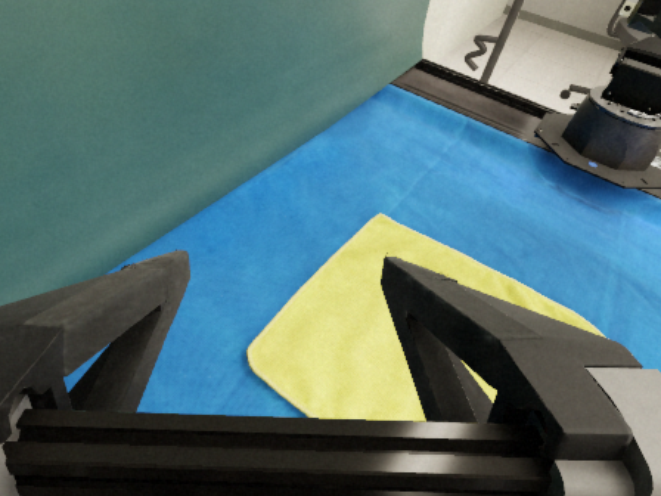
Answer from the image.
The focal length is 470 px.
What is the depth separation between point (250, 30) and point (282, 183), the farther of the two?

About 5.5 inches

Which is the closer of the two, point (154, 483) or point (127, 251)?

Point (154, 483)

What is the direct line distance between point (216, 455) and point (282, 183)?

About 22.3 inches

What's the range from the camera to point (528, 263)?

About 24.2 inches

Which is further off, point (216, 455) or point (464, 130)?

Point (464, 130)

